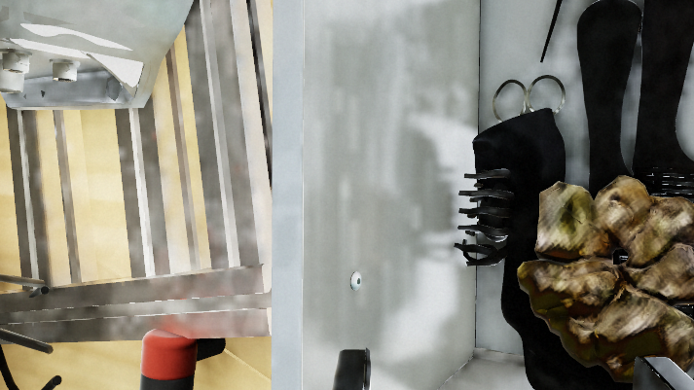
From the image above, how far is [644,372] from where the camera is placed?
14.9cm

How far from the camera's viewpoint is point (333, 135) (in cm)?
30.8

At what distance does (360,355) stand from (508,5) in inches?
13.22

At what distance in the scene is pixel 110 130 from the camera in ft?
1.62

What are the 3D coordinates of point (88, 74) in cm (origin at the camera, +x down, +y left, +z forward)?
(-7.9, 16.9, 42.9)

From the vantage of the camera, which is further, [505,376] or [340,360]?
[505,376]

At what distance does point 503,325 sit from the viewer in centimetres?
43.7

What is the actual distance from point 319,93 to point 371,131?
46 millimetres

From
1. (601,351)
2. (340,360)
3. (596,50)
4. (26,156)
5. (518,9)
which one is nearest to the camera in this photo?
(340,360)

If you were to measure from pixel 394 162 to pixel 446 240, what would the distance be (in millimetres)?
79

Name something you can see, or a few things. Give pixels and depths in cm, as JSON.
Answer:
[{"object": "scissors", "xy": [525, 90], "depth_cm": 42.1}, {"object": "gold brown scrunchie", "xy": [563, 277], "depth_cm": 34.9}]

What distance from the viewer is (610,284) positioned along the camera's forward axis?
1.130 ft

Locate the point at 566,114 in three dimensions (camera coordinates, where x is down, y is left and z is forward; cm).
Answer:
(-5.0, -13.7, 41.0)

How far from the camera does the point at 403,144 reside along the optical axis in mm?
362

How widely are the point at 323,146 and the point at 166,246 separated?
15.3cm

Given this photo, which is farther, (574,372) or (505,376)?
(505,376)

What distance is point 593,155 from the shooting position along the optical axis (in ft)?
1.28

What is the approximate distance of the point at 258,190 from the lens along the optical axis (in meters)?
0.37
